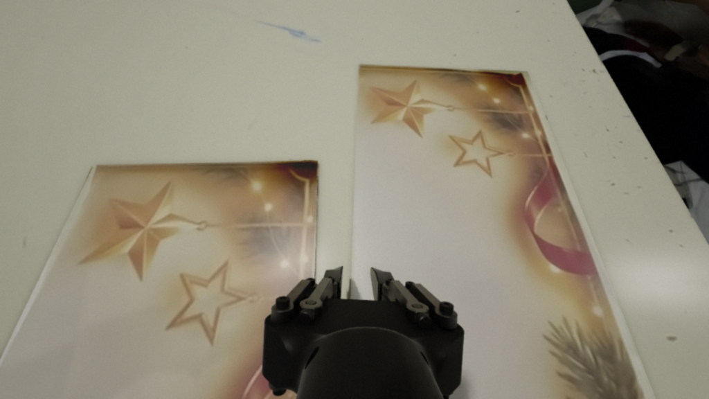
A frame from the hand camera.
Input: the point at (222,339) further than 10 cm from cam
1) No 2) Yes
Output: 2
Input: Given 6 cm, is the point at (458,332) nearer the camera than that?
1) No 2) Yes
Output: 1
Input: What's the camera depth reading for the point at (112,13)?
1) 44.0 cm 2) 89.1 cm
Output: 1
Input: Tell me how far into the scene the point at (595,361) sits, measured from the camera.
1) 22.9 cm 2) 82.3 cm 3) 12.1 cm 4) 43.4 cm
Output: 1
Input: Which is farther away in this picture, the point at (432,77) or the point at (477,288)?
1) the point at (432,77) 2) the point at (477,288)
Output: 1
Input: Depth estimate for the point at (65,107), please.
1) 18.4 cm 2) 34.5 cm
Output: 2
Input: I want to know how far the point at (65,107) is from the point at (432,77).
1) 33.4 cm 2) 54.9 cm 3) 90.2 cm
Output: 2
